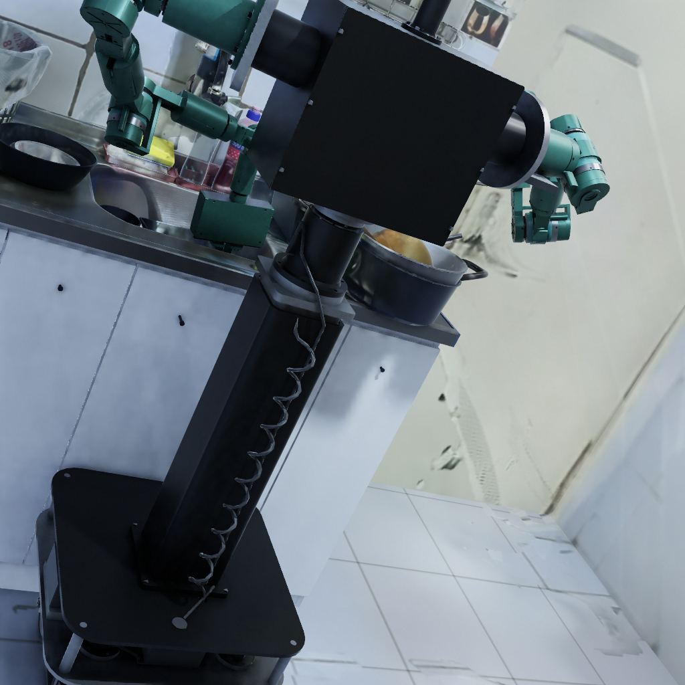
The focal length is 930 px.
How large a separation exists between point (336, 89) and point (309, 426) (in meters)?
0.932

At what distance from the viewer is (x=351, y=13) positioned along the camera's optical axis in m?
1.294

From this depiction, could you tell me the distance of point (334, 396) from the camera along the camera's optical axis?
2070 millimetres

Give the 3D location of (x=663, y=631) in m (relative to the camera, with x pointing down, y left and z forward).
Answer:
(0.938, -1.040, 3.023)

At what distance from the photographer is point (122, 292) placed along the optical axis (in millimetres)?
1787

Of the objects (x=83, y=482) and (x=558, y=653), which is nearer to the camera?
(x=83, y=482)

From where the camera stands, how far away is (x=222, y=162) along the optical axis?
7.403ft

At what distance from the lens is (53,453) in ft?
6.297

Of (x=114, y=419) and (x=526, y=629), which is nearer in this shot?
(x=114, y=419)

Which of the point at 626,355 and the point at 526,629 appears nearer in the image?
the point at 526,629

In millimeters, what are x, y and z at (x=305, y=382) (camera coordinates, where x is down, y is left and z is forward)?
(70, 64, 1603)

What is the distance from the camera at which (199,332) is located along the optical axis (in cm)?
188.3

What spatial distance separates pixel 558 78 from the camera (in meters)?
2.662

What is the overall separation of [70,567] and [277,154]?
2.749 feet

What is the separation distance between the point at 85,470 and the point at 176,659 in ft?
1.484

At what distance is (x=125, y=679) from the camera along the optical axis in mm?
1644

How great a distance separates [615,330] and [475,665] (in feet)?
4.174
